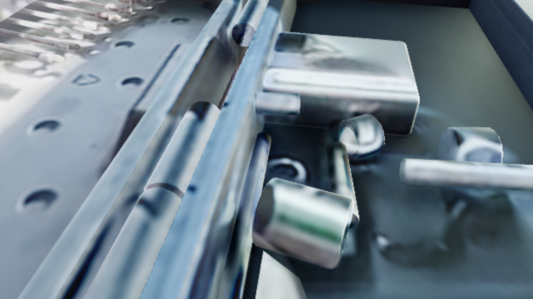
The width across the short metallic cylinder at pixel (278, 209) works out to 25 millimeters.
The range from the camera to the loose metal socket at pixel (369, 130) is 191 millimeters.
